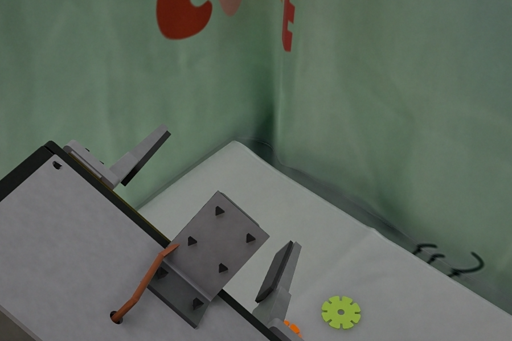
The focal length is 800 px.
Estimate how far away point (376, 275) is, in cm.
69.8
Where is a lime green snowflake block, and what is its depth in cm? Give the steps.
Location: (351, 315)
Edges: (321, 312), (359, 312)
Size in pixels = 359 - 321 = 38 px
Physical size ~ 3.1 cm
Depth = focal length * physical size / size in pixels = 800 * 3.1 / 38 = 65.3 cm
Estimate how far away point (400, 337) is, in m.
0.653
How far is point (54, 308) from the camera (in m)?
0.266
